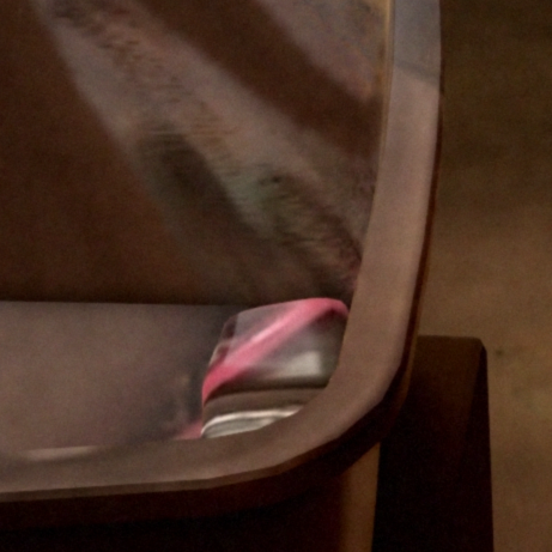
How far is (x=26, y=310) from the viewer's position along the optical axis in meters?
0.412

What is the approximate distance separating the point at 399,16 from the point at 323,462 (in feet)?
0.392

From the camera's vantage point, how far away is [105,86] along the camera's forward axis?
0.383 meters

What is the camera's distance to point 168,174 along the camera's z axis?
39.1cm

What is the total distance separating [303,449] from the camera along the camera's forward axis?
208mm

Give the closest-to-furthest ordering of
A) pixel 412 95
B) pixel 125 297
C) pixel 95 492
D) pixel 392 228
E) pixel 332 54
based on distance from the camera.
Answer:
pixel 95 492
pixel 392 228
pixel 412 95
pixel 332 54
pixel 125 297

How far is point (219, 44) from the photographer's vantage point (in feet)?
1.223

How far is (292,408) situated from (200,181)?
0.068 metres

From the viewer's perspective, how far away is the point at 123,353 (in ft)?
1.291

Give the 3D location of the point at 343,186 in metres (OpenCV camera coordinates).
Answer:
(0.015, -0.020, 0.384)

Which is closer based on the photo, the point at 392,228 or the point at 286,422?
the point at 286,422

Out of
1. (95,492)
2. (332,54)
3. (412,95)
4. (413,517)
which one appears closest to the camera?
(95,492)

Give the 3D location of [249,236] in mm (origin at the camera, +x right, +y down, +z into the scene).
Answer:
(-6, -9, 395)

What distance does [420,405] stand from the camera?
1.223 feet

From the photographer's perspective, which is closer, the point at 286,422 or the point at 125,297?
the point at 286,422

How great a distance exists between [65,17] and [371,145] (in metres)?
0.071

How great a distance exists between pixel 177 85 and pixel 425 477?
0.100m

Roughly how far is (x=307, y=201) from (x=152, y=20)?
5.2cm

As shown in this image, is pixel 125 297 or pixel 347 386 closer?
pixel 347 386

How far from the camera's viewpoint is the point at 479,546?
1.282 feet

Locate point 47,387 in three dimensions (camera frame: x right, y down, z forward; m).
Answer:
(-0.050, 0.024, 0.385)

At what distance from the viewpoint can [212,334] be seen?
0.396m

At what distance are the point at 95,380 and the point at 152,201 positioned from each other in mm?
42
